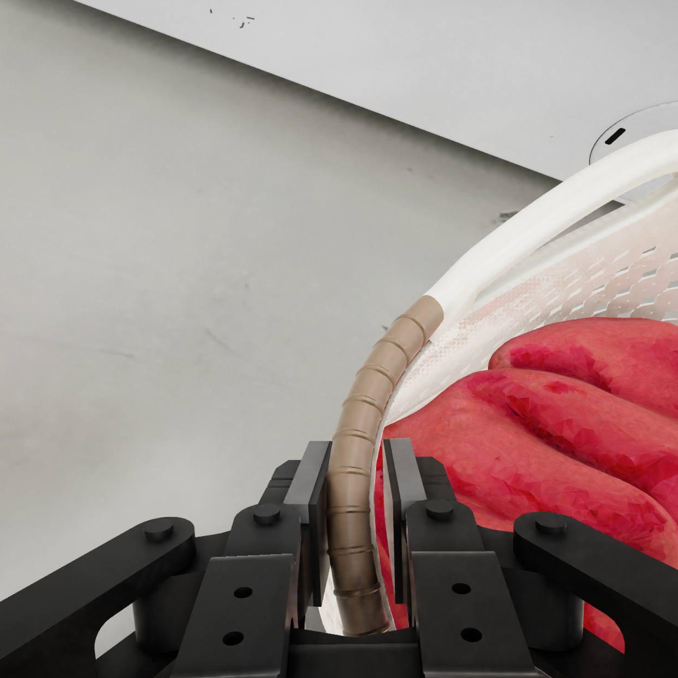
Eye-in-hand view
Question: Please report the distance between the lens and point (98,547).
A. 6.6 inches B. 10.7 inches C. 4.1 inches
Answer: C. 4.1 inches

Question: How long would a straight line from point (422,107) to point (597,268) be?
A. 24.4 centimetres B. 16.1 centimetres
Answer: A. 24.4 centimetres

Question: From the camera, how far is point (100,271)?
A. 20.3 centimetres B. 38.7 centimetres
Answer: B. 38.7 centimetres

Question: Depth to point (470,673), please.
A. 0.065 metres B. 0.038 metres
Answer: A. 0.065 metres

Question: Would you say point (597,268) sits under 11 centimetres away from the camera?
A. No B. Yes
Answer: A. No

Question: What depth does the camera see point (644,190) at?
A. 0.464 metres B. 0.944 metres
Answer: A. 0.464 metres

